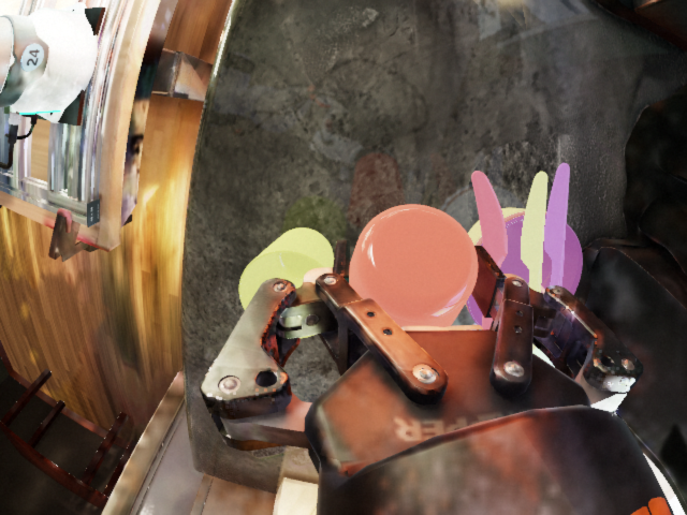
<question>What is the distance between the camera and the purple knife at (x=554, y=244), in meters?</question>
<answer>0.223 metres</answer>
<question>I'm trying to tell which is farther from the camera, the red knife at (x=490, y=202) or the spot at pixel (x=227, y=382).</question>
<answer>the red knife at (x=490, y=202)</answer>
<question>From the camera, how far is the yellow-green knife at (x=538, y=190), in meters?</question>
<answer>0.208 metres</answer>
